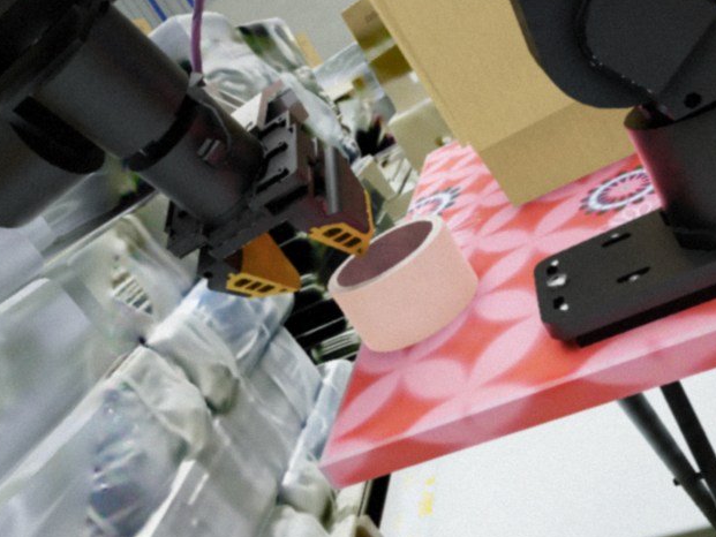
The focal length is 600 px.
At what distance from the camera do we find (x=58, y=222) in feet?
3.572

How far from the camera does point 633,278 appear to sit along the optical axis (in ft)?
0.865

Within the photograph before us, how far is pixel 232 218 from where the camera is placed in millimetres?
325

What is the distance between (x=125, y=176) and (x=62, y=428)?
0.571 metres

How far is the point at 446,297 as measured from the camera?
0.370m

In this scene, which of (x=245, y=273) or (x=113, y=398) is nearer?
(x=245, y=273)

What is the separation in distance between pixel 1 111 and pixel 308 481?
113.0 cm

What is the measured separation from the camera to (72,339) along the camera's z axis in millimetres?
1031

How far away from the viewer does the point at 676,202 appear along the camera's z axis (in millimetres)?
255

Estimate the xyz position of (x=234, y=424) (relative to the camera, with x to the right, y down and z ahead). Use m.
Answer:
(-0.251, 0.318, 1.216)

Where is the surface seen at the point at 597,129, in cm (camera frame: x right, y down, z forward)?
(17.5, -10.1, 43.3)

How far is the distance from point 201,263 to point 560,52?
23.2cm

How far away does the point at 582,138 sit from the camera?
438 mm

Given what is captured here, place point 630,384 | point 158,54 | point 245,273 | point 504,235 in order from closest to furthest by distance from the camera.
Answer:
point 630,384 < point 158,54 < point 245,273 < point 504,235

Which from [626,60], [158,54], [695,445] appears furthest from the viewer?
[695,445]

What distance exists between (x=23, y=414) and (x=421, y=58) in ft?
2.674

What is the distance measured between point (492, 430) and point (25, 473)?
2.622 feet

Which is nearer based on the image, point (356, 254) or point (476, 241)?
point (356, 254)

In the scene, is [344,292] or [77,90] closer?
[77,90]

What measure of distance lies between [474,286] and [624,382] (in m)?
0.142

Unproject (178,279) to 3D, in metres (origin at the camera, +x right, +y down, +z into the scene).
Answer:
(-0.378, 0.023, 1.254)

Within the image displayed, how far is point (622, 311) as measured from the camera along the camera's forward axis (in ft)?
0.856

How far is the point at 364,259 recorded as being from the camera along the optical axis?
0.437 metres
